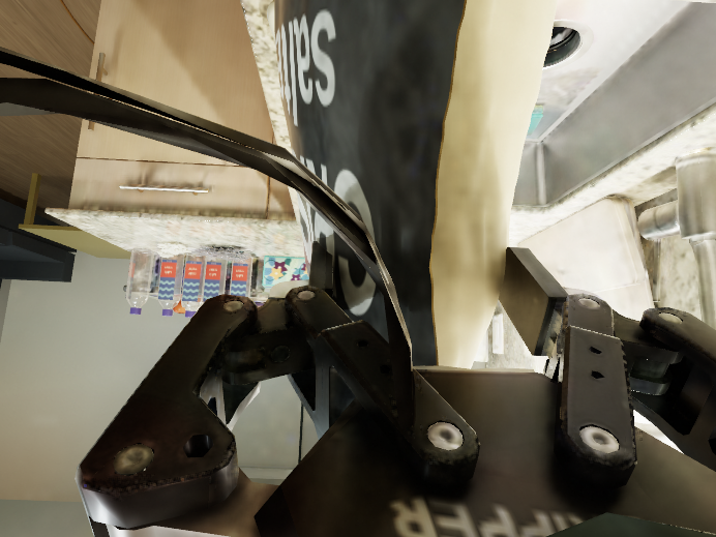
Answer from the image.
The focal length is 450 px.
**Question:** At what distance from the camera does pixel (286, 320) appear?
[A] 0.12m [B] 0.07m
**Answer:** A

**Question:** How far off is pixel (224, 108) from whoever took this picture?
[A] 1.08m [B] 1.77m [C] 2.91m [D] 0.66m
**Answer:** A

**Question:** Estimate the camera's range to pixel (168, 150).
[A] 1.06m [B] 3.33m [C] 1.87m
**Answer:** A

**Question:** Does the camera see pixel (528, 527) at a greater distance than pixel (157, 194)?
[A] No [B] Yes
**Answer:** A

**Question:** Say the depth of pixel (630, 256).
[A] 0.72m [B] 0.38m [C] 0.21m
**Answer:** A

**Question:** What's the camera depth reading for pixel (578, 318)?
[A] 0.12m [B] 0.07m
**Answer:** A

